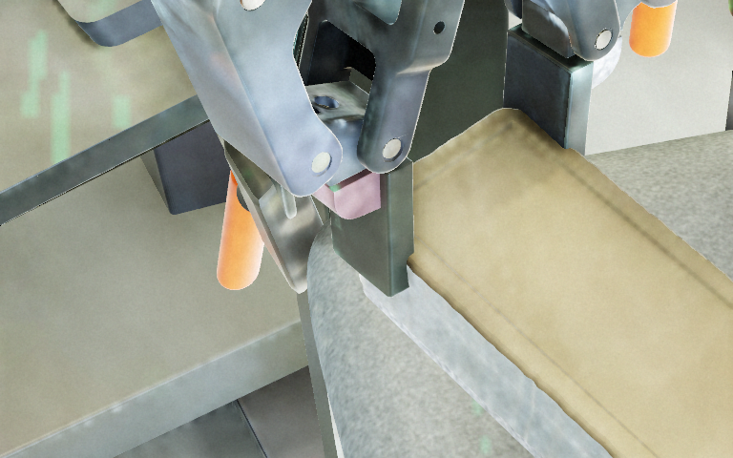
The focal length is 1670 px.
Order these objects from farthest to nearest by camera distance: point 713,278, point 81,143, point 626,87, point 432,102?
point 626,87 > point 432,102 > point 81,143 > point 713,278

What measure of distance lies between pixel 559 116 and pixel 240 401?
3.272 feet

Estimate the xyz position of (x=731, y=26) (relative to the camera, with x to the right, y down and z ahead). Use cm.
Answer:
(35.9, -20.0, 164.7)

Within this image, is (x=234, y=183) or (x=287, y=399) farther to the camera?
(x=287, y=399)

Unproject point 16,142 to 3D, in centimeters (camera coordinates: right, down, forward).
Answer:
(-11.5, -2.8, 54.9)

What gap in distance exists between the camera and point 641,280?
36.5 centimetres

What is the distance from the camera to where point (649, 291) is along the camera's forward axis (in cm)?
36.4

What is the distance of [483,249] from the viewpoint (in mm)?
370

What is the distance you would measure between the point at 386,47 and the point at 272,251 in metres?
0.29

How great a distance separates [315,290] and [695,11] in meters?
1.18

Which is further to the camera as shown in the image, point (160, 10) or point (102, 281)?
point (102, 281)

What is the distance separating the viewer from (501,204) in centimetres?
37.8

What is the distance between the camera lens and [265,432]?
1335 millimetres

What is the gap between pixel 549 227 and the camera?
37.4 cm

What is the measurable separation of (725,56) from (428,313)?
1.30 m

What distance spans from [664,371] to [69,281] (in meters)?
1.02

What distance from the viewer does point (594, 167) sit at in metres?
0.38

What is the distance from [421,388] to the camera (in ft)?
1.68

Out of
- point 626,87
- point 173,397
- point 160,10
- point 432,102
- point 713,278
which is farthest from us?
point 626,87

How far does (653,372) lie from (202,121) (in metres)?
0.26

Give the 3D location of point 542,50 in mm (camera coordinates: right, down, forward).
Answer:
(40, -40, 379)

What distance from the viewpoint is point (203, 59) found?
1.026 ft

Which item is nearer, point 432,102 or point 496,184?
point 496,184
